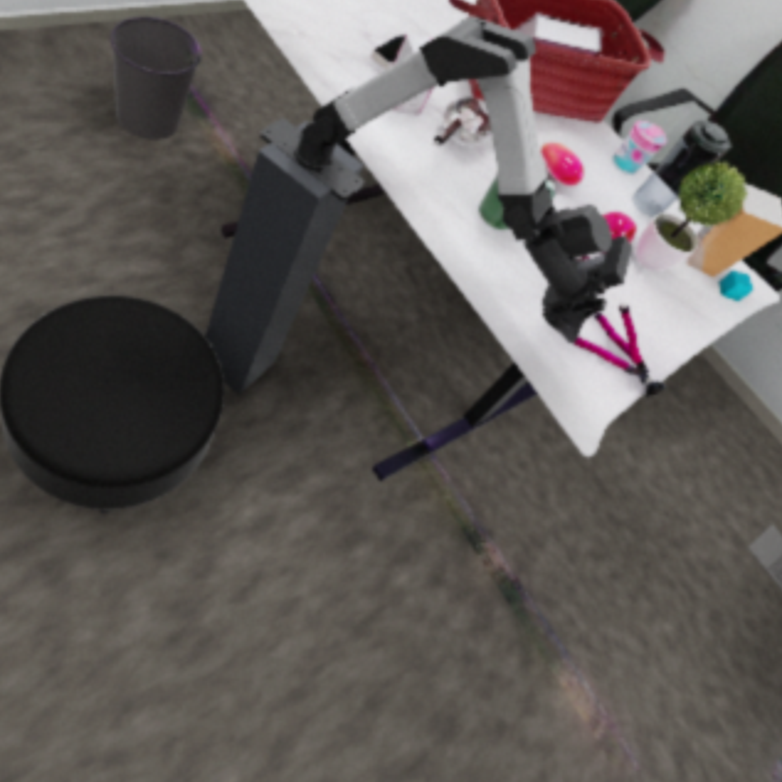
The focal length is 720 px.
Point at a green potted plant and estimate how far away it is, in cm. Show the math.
Pixel: (669, 242)
Endpoints: (641, 265), (733, 172)
Size in the image = √((733 - 641)² + (265 - 172)²) = 131 px
Actual size ≈ 23.1 cm
Distance from the camera = focal length × actual size / size in the image = 720 × 23.1 / 131 = 127.0 cm
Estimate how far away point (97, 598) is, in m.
1.437
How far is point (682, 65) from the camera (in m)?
2.198
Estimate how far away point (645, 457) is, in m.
2.096
